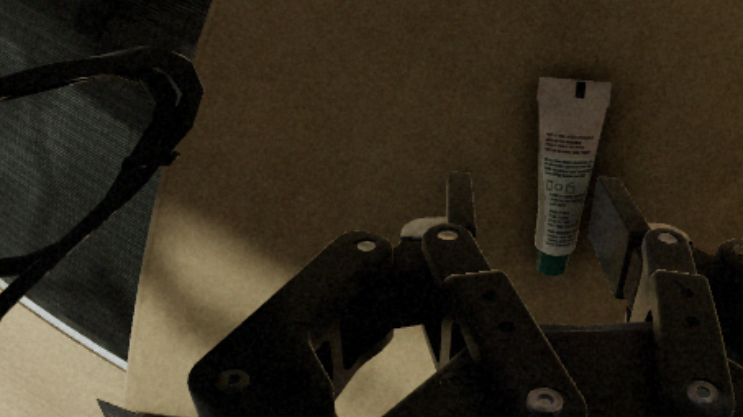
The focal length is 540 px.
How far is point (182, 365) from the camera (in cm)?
23.2
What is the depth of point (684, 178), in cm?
18.3
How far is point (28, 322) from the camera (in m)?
0.335
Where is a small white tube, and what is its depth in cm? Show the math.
Location: (560, 169)
Edge pixels: (557, 255), (575, 80)
Size in the image = sqrt((575 - 557)^2 + (255 - 80)^2) = 176 px
Real size ≈ 5.9 cm
Depth = focal length * real size / size in the image = 540 * 5.9 / 176 = 18.1 cm
